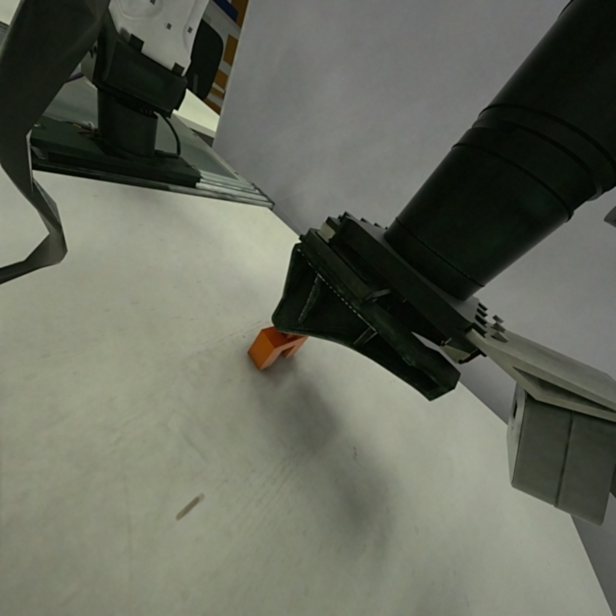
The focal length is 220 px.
3D dist the surface at (x=357, y=75) to the orange fork-shaped bracket located at (x=267, y=341) (millimeters) ... 508
measured depth of the orange fork-shaped bracket located at (x=267, y=341) (millimeters) ... 185
the surface at (x=194, y=15) observed depth (millimeters) ... 212
the surface at (x=399, y=474) camera depth (millimeters) ... 201
the surface at (x=315, y=332) depth value (millimeters) ... 145
less depth (the surface at (x=357, y=75) vs the surface at (x=254, y=469)) ... surface at (x=254, y=469)
more distant: the surface at (x=285, y=448) or the surface at (x=438, y=69) ... surface at (x=438, y=69)
